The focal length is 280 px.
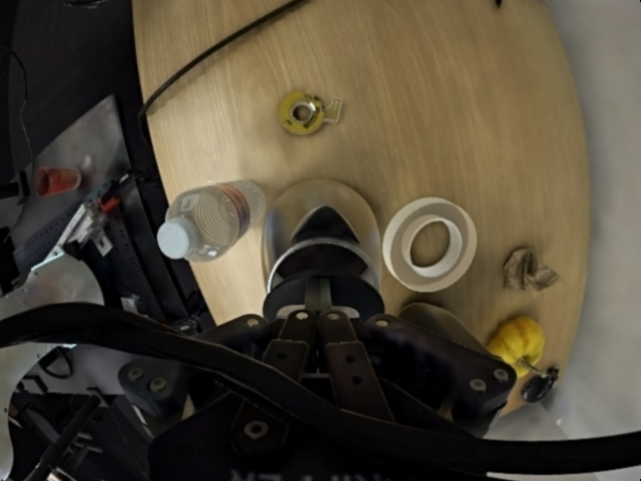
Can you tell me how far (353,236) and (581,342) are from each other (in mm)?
842

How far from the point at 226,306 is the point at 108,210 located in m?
0.269

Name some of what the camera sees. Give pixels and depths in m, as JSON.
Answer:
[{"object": "crumpled brown napkin", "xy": [518, 261], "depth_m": 0.366}, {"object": "red cup", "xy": [47, 185], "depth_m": 0.312}, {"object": "white translucent tape roll", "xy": [456, 258], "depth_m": 0.346}, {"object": "yellow pumpkin", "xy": [519, 348], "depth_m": 0.354}, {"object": "clear water bottle", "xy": [242, 209], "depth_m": 0.237}, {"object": "yellow tape roll", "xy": [300, 96], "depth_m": 0.304}]

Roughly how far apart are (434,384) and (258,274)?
0.320 meters

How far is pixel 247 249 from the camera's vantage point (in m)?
0.369

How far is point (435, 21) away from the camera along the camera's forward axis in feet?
0.939

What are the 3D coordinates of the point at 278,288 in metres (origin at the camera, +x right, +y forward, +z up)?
(-0.024, 0.151, -0.027)

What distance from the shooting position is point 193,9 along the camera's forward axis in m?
0.274

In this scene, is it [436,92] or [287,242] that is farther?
[436,92]

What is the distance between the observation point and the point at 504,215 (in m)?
0.362

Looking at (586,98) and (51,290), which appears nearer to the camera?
(51,290)

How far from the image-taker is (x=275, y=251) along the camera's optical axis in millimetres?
196

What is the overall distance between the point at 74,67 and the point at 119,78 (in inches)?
16.94

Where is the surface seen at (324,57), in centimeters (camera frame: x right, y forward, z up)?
(0.5, 30.5, 23.8)

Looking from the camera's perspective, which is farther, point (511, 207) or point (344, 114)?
point (511, 207)

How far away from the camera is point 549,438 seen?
0.380 meters

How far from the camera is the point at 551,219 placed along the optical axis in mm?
364

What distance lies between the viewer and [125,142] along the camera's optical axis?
36.5 centimetres
